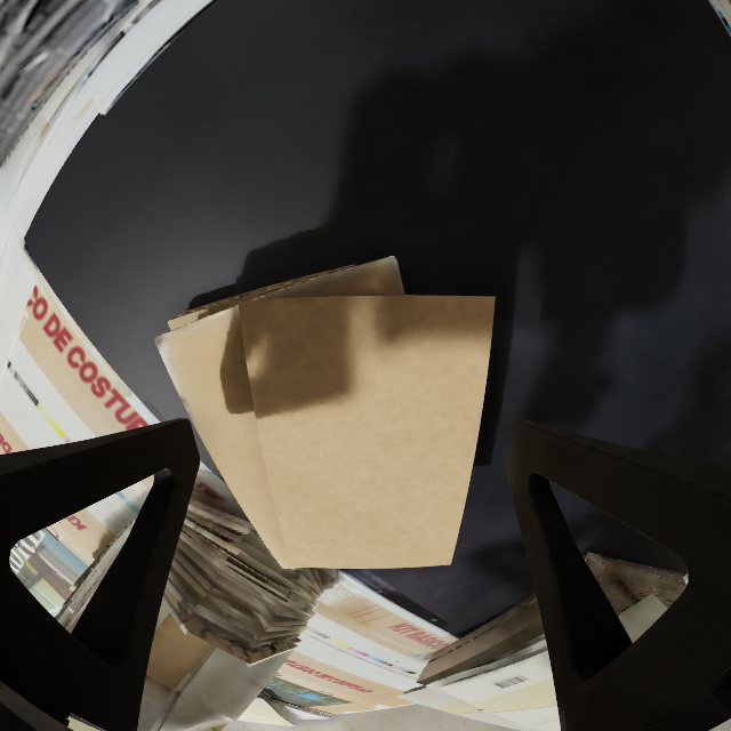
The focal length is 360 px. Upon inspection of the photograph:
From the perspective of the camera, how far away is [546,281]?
0.395 ft

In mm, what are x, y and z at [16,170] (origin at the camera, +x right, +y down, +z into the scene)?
(-171, -95, 95)

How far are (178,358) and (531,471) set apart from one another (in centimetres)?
9.6

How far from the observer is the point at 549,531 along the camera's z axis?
2.53 inches

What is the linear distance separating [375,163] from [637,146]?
4.34 inches

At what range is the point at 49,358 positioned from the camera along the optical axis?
13.4cm

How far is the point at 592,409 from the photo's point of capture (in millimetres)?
143

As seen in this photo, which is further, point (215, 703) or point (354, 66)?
point (215, 703)

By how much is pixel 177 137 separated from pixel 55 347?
119 mm

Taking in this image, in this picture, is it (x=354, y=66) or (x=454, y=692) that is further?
(x=454, y=692)

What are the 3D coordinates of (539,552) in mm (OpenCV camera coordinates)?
(38, 41, 64)

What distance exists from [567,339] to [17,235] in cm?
26.1

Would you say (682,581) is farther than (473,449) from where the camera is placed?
Yes

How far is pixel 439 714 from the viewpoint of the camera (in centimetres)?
31.4

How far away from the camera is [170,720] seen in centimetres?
10.2

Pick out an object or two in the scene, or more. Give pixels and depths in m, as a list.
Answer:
- brown kraft cards (382, 434): 0.098 m

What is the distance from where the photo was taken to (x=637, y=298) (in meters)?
0.121

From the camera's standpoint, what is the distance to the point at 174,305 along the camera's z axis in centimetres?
12.5
